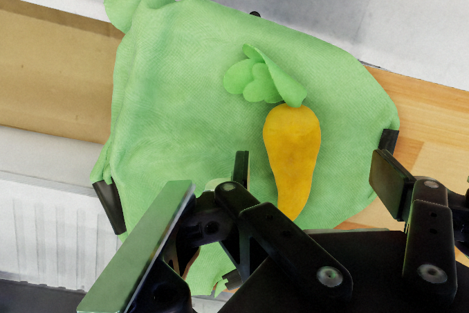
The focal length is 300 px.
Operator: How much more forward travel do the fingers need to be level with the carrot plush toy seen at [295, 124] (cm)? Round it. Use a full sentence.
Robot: Along where the gripper points, the separation between its tips and the carrot plush toy seen at [295, 124] is 3 centimeters.
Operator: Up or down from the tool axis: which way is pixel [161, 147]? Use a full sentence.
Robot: In the end effector's frame, the vertical direction toward pixel [161, 147] is down.
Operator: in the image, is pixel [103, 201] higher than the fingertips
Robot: No.
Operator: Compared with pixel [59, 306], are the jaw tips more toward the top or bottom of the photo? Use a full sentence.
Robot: The jaw tips are nearer the top of the photo than pixel [59, 306].
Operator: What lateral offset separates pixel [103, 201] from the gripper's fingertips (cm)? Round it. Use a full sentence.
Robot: With respect to the gripper tips, the lateral displacement of pixel [103, 201] is 16 centimeters left.
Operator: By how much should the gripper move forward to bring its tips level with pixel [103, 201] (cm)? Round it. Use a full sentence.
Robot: Along the tool axis, pixel [103, 201] sits beyond the tool tip by 6 centimeters.
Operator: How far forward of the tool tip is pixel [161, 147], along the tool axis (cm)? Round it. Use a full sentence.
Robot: The axial distance from the jaws to pixel [161, 147] is 7 centimeters.
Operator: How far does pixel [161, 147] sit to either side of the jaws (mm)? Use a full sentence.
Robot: The lateral offset of pixel [161, 147] from the gripper fingertips is 108 millimeters left.
